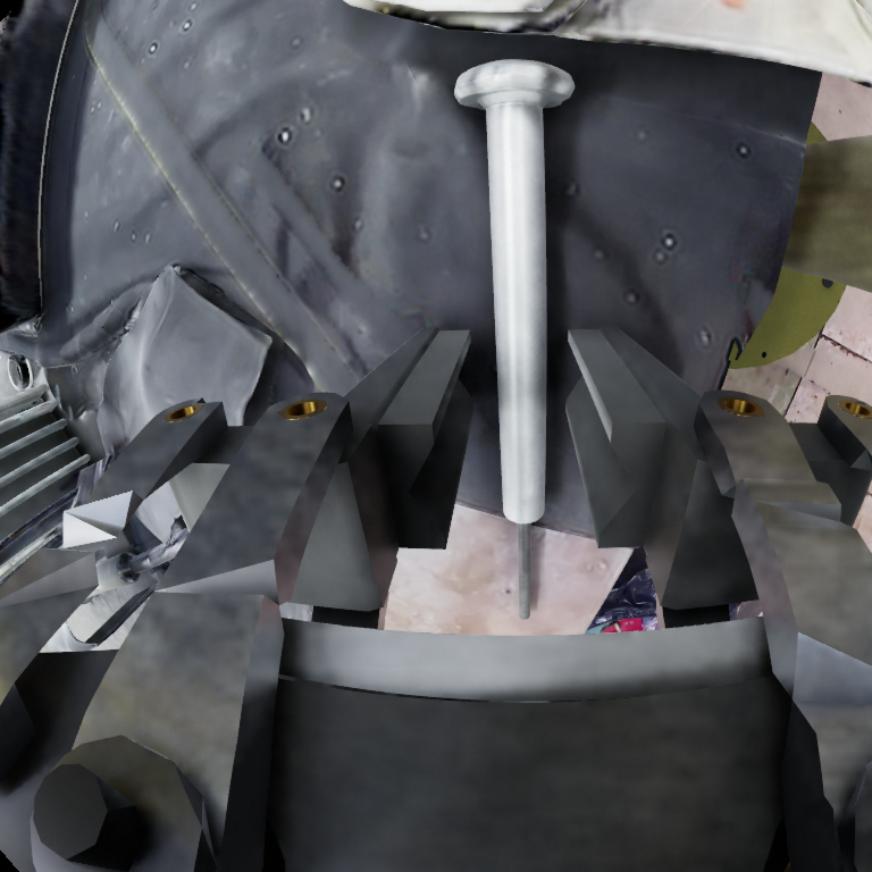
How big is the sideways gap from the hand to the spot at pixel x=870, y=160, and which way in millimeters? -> 276 mm right.
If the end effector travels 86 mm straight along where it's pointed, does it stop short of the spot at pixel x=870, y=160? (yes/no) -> Yes.
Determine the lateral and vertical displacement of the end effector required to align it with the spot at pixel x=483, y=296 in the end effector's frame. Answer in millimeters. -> 9 mm left; 18 mm up.
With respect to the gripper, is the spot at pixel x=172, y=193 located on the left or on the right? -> Left.
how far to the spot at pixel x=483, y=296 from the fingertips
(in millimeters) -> Roughly 21 mm.
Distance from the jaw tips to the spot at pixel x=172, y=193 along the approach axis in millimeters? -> Roughly 10 mm.
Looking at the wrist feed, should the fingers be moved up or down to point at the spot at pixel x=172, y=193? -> Up.
